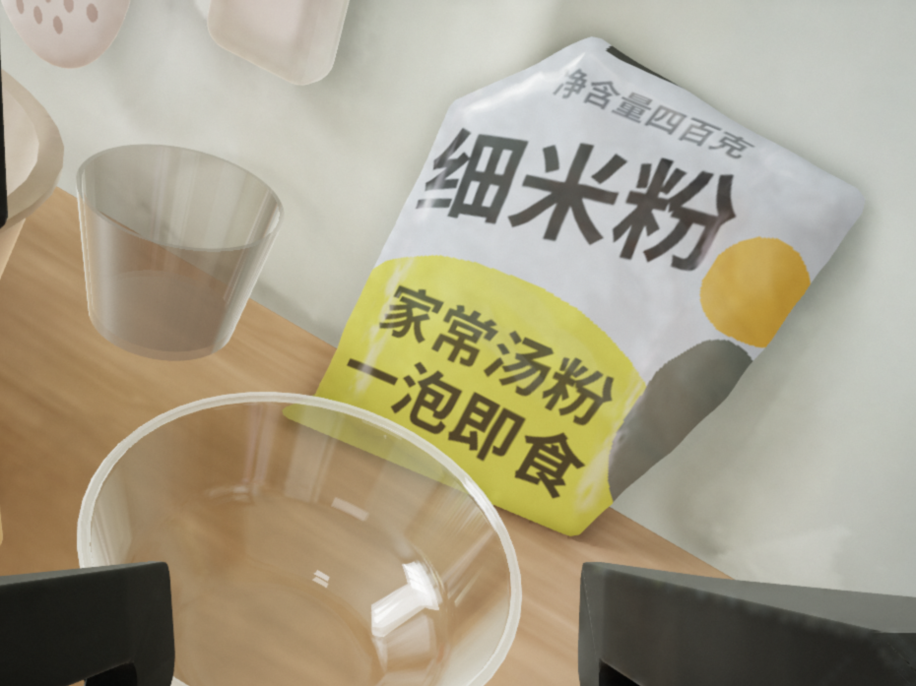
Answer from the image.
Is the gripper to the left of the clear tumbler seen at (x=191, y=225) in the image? no
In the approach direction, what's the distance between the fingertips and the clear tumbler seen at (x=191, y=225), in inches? 13 inches
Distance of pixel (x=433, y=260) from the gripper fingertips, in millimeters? 260 millimeters
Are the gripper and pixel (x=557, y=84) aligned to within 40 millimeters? no
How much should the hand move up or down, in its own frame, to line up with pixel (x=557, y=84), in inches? 3 inches up
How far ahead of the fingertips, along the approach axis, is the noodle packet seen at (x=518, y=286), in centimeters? 25 centimeters
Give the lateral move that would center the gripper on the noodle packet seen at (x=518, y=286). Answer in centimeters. 4 centimeters to the right
